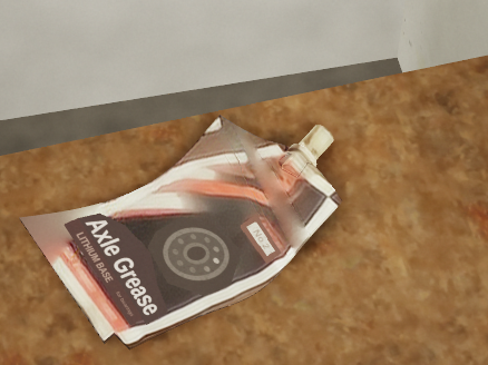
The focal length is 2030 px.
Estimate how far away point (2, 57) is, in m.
2.199
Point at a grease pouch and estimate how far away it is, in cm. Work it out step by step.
Pixel: (107, 253)
Endpoints: (68, 291), (316, 164)
Apparent span = sqrt((316 - 68)^2 + (291 - 164)^2) = 279 px
True span: about 17.2 cm
Depth = focal length * true span / apparent span = 2030 * 17.2 / 279 = 125.1 cm
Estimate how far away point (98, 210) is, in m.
1.238
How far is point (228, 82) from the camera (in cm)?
232.4
